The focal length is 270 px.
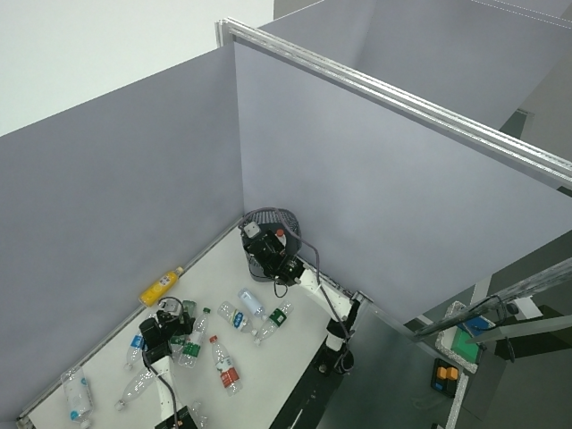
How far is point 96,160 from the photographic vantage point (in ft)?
2.205

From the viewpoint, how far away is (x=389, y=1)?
1523 mm

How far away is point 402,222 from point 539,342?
1076 millimetres

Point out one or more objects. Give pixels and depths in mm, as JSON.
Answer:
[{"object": "clear plastic bottle", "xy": [229, 378], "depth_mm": 1006}, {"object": "yellow plastic bottle", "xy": [153, 292], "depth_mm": 1166}]

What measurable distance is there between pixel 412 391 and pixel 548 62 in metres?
1.664

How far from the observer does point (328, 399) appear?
3.427 feet

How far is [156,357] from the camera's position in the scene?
0.878m

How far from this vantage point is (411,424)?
1.023 metres

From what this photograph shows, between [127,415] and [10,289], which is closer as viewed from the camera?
[10,289]

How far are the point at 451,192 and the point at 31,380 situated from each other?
58.33 inches

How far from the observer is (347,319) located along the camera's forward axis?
763 millimetres

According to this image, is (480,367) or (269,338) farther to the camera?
(269,338)

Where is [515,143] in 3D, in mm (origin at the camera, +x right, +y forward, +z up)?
(480, 559, 149)

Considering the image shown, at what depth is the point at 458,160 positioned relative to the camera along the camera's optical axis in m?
0.654

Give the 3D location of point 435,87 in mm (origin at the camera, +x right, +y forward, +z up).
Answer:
(928, 1654, 789)

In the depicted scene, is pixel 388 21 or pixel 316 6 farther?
pixel 388 21

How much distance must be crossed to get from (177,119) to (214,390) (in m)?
0.996

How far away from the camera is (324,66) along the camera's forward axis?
2.304 ft
